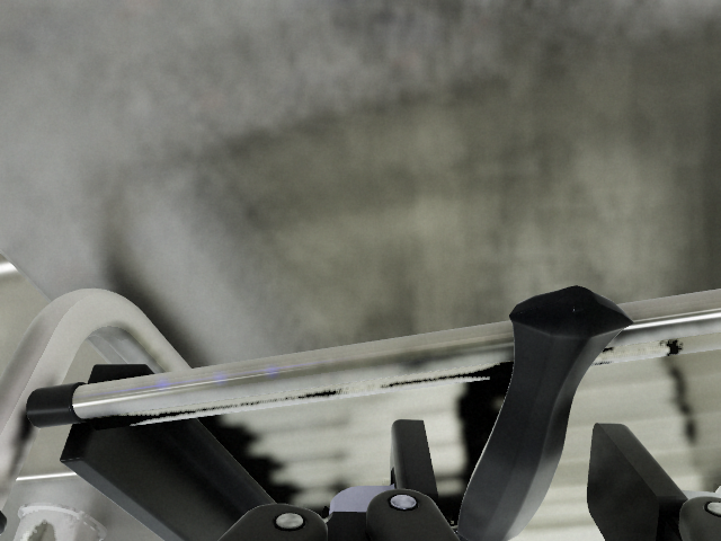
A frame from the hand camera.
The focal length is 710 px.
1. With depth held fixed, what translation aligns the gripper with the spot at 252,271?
Translate 0.071 m to the left and 0.028 m up.
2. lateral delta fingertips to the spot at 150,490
Approximately 0.095 m to the left.
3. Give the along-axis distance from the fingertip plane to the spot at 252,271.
Looks like 0.080 m.
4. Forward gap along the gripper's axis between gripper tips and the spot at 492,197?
0.055 m or so.
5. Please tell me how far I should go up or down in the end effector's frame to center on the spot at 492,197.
In the gripper's own frame, the vertical correction needed to align with the spot at 492,197 is 0.055 m up.
